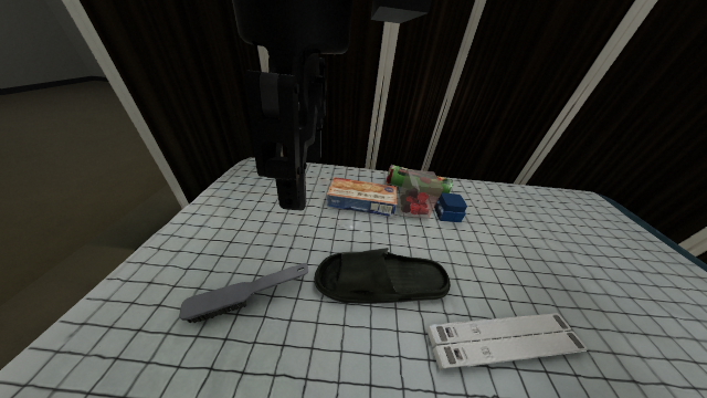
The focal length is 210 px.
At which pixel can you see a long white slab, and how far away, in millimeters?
(555,334), 358 millimeters

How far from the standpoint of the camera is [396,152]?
3.639 ft

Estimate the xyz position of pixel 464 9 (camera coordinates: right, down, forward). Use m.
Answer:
(0.469, -0.801, 0.877)

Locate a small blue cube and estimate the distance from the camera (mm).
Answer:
[445,210], 566 mm

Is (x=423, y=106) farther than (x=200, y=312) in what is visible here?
Yes

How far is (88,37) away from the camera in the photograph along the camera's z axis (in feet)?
1.816

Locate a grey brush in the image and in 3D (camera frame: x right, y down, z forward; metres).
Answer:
(207, 304), at (-0.241, 0.173, 0.341)

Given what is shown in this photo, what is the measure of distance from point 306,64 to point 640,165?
3.850 ft

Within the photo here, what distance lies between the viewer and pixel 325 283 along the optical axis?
0.409 meters

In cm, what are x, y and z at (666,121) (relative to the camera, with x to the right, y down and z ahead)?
(97.5, -24.3, 64.6)

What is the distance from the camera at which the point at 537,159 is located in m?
0.906

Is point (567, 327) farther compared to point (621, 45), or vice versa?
point (621, 45)

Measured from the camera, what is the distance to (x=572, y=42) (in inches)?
28.36

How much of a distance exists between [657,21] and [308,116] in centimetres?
109.9

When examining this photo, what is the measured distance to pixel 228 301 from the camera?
347 mm

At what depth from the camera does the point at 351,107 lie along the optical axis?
2.885 feet

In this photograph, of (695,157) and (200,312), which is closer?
(200,312)

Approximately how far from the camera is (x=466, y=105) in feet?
3.494

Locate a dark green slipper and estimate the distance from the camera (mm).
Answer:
[415, 276], 430 mm

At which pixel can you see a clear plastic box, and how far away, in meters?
(419,205), 0.562 meters

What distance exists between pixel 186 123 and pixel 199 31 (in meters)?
0.312

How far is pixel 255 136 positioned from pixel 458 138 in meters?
1.254
